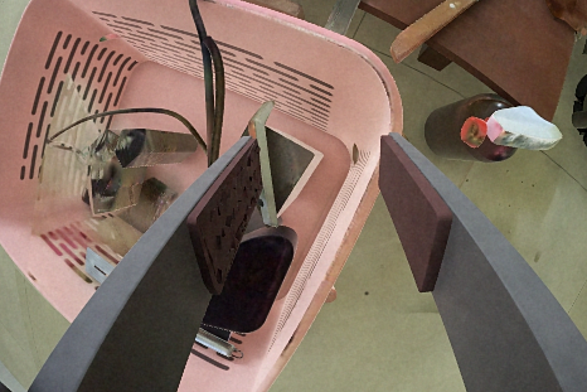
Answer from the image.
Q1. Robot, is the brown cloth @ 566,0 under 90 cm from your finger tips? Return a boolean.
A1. true

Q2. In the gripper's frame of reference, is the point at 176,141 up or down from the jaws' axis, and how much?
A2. down 55 mm

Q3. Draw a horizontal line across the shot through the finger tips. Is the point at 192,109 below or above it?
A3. above

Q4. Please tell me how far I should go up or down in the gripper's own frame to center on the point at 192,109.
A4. down 24 mm

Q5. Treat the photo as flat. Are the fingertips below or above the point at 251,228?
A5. above

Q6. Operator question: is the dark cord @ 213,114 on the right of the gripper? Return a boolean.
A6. false

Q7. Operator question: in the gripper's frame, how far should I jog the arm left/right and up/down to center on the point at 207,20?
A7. left 90 mm; up 75 mm

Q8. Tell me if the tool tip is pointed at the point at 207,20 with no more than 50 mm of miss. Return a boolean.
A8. false

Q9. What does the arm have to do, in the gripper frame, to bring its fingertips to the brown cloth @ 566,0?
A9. right 286 mm; up 157 mm; forward 177 mm

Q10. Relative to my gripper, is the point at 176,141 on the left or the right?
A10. left

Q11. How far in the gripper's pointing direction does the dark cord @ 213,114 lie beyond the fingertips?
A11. roughly 72 mm

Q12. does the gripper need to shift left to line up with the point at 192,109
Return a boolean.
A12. true

